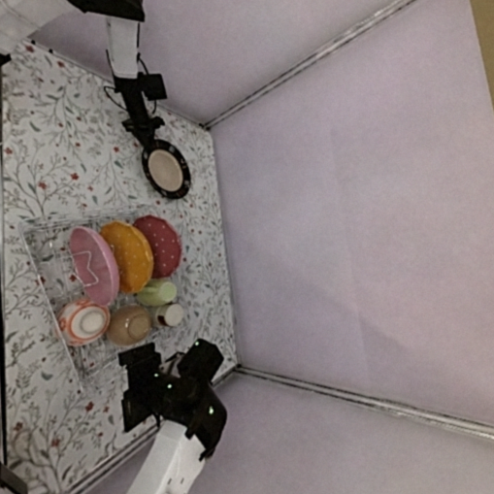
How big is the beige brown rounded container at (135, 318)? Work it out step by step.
True span ≈ 10.9 cm
Edge pixels: (114, 312), (142, 340)
Span in the image = sqrt((142 - 114)^2 + (340 - 312)^2) = 40 px
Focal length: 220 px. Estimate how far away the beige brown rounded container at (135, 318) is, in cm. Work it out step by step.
Distance = focal length * true span / span in the image = 220 * 10.9 / 40 = 60.0 cm
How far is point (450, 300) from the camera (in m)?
0.620
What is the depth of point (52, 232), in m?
0.564
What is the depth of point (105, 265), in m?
0.545
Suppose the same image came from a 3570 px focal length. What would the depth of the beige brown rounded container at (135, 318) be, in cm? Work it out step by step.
Distance = focal length * true span / span in the image = 3570 * 10.9 / 40 = 972.8 cm
